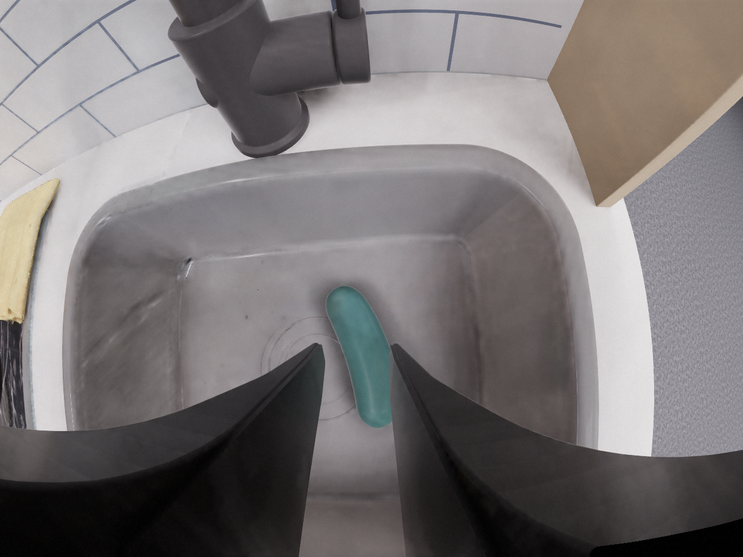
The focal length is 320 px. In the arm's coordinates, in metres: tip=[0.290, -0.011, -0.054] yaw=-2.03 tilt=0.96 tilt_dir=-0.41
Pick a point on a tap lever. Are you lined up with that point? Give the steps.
Tap lever: at (352, 42)
Spot straight below the gripper: (365, 351)
Error right in the picture ~ 0.002 m
Error up in the picture ~ 0.089 m
Picture right, in the arm's axes = (cos(yaw), sin(yaw)) = (cos(-2.03), sin(-2.03)) = (-0.443, -0.896)
Picture up, in the arm's axes = (-sin(yaw), cos(yaw)) = (0.896, -0.443)
Move = error right * picture right + error up * picture up = 0.002 * (-0.443, -0.896) + 0.089 * (0.896, -0.443) = (0.079, -0.041) m
Target = tip + move = (0.290, -0.011) + (0.079, -0.041) = (0.369, -0.052) m
Length of the move = sqrt(0.079**2 + (-0.041)**2) = 0.089 m
Lined up (within 0.02 m)? 0.089 >= 0.02, so no
